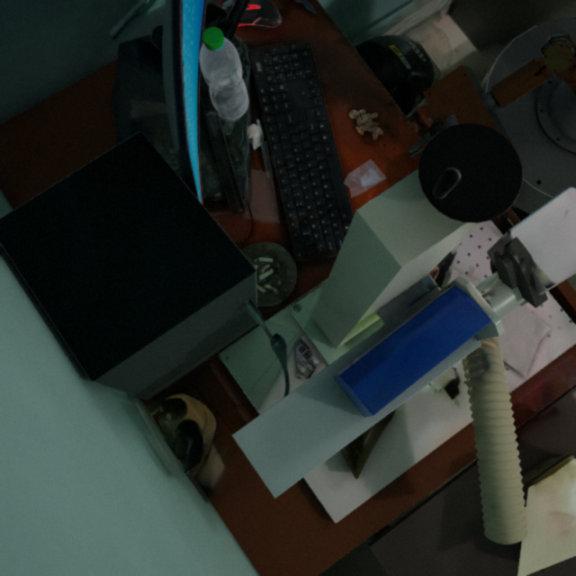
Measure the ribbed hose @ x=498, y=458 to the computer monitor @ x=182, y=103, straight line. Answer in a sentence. From the ribbed hose @ x=498, y=458 to the computer monitor @ x=182, y=103 it is 2.3 ft.
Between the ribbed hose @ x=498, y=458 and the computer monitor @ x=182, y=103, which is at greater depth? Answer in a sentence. Comparing how far the ribbed hose @ x=498, y=458 and the computer monitor @ x=182, y=103 are from the camera, the farther is the ribbed hose.
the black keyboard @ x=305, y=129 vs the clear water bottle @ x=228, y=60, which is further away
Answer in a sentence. Between the black keyboard @ x=305, y=129 and the clear water bottle @ x=228, y=60, the object deeper in the scene is the black keyboard.
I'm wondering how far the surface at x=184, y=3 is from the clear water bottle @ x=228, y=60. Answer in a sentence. Taking depth into account, the clear water bottle @ x=228, y=60 and the surface at x=184, y=3 are 0.6 ft apart.
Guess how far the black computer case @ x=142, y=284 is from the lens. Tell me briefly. The depth of the black computer case @ x=142, y=284 is 2.8 ft.
